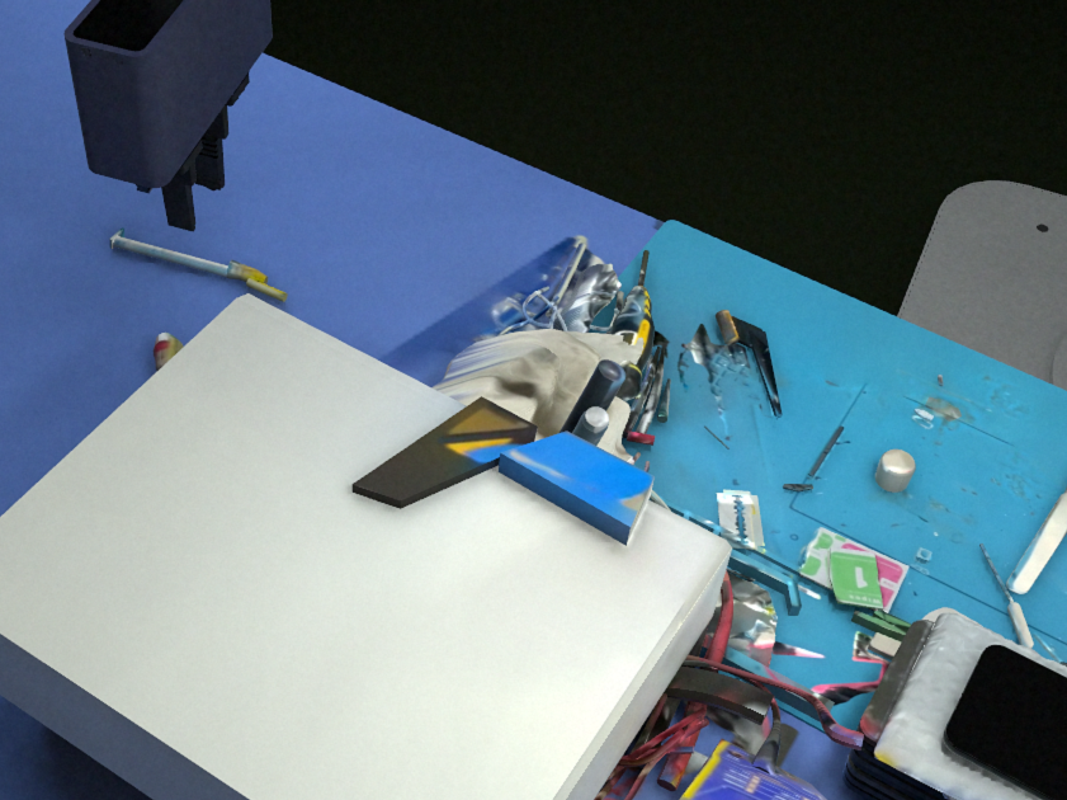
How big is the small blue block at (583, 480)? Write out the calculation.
Real size ≈ 6.2 cm
Endpoints: (519, 446), (641, 511)
Apparent size = √((641 - 519)² + (511 - 446)²) = 138 px
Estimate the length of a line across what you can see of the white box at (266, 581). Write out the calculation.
Real size ≈ 27.8 cm
Endpoints: (51, 470), (617, 763)
Apparent size = √((617 - 51)² + (763 - 470)²) = 637 px
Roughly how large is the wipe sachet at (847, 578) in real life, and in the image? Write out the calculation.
Real size ≈ 2.6 cm
Endpoints: (830, 578), (878, 578)
Apparent size = 878 - 830 = 48 px
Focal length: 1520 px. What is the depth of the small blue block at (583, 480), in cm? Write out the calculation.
Distance = focal length × real size / apparent size = 1520 × 6.2 / 138 = 68.3 cm
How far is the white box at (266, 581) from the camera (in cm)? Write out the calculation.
Distance = focal length × real size / apparent size = 1520 × 27.8 / 637 = 66.3 cm
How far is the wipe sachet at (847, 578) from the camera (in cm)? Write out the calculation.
Distance = focal length × real size / apparent size = 1520 × 2.6 / 48 = 82.3 cm
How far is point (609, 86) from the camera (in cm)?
226.0
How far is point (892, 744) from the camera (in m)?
0.658
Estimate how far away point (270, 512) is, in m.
0.668
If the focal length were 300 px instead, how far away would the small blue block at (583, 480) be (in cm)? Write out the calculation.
Distance = focal length × real size / apparent size = 300 × 6.2 / 138 = 13.5 cm
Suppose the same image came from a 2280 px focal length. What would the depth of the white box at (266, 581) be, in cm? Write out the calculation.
Distance = focal length × real size / apparent size = 2280 × 27.8 / 637 = 99.5 cm
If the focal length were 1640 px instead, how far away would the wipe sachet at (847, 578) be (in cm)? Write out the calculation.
Distance = focal length × real size / apparent size = 1640 × 2.6 / 48 = 88.8 cm
